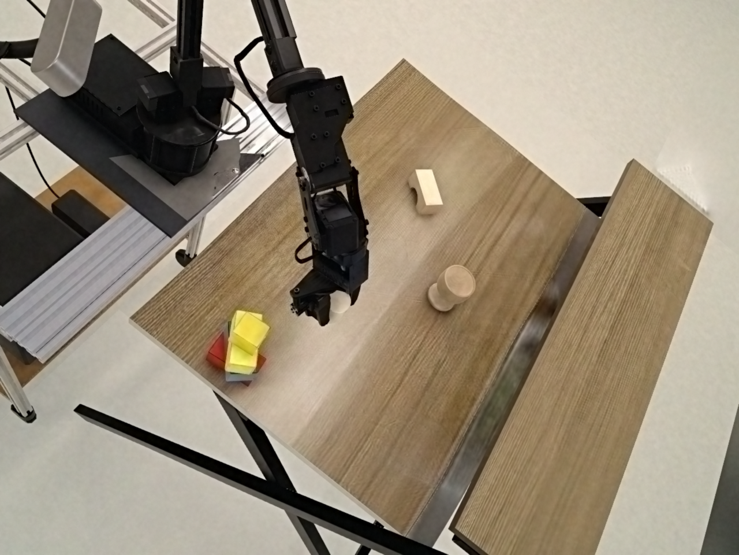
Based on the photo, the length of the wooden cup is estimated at 7.1 cm.
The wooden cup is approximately 4.6 cm in width.
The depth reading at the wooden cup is 84.9 cm.
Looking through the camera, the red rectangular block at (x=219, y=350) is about 69.5 cm away.
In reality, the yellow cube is 3.1 cm wide.
